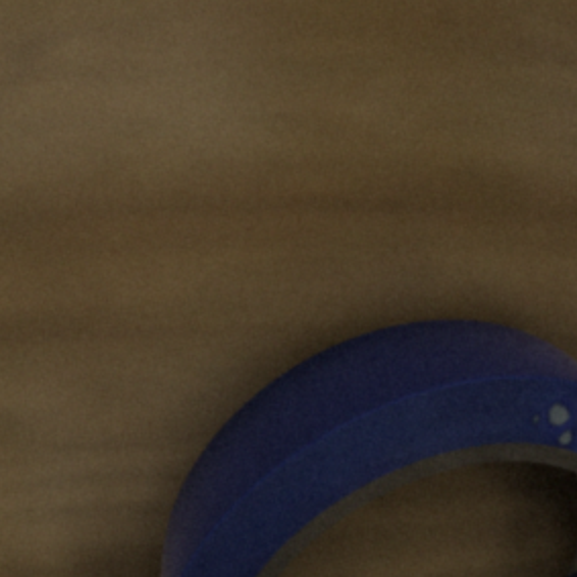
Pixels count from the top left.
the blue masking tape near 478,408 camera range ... 8.5 cm.
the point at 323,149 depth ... 9.9 cm.
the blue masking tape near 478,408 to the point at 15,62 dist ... 8.2 cm.
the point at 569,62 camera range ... 10.0 cm.
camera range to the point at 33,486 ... 10.5 cm.
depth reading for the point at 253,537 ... 8.6 cm.
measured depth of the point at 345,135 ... 9.9 cm.
